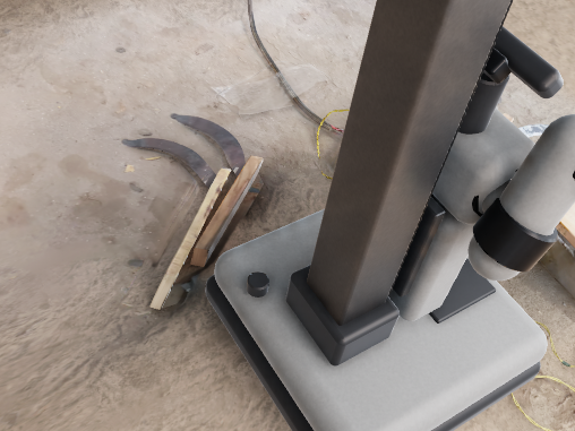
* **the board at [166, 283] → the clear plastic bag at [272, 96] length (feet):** 2.3
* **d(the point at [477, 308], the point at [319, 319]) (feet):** 1.1
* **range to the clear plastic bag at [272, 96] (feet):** 6.2
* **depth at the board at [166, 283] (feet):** 4.7
